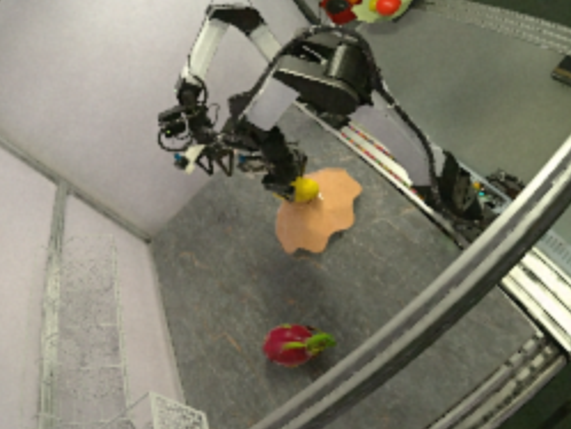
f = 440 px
The red dragon fruit @ (292, 342) to the light orange bowl @ (292, 228), how far? In inches, please. Number only.
12.2
how much further is the light orange bowl @ (292, 228) than the spot at (230, 145) from the cam
In inches, please. Number only.
5.3
Which is farther from the spot the photo was taken from, the red dragon fruit @ (292, 342) or the spot at (255, 207)?
spot at (255, 207)
what depth is the spot at (342, 306) at
In inches, please. Number only.
34.6
Could you estimate how far the spot at (182, 86) is from the camera? In inches, please. Number only.
41.2
What is the distance between the camera and the spot at (333, 317)? In inches, please. Number only.
34.5
what is distance of the spot at (471, 391) to the camera
In inches, please. Number only.
24.8
